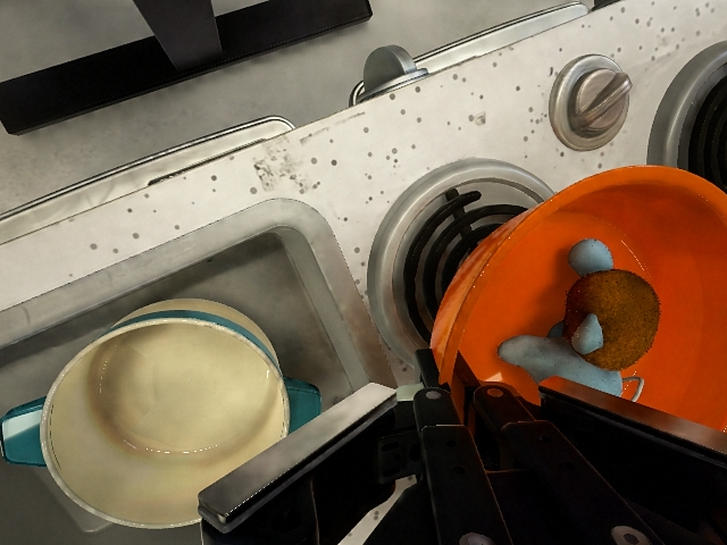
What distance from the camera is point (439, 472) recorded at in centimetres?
8.4

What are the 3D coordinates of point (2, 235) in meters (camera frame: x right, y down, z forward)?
(-0.257, -0.026, 0.289)

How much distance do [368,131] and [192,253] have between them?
0.358 ft

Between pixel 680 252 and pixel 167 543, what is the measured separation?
328mm

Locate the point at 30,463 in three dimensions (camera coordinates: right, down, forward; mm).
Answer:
(-170, 98, 208)

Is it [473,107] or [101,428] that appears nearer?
[473,107]

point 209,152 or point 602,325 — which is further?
point 209,152

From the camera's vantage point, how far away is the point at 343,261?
0.221m

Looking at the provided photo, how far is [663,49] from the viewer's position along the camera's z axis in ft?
0.819

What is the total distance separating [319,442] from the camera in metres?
0.095

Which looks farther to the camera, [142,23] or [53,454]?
[142,23]

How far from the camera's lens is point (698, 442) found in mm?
91

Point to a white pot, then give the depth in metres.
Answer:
[155, 396], 0.270 metres

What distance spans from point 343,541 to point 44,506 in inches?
7.57

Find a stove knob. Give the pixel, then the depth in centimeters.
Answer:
[598,93], 23.1 centimeters

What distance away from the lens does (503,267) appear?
0.587ft

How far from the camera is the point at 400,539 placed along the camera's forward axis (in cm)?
7.5

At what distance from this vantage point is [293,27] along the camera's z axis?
2.208 feet

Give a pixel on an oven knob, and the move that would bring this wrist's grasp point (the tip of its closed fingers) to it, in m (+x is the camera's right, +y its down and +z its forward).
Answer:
(379, 73), offset (-0.019, -0.168, 0.090)

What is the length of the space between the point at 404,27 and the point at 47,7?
22.68 inches
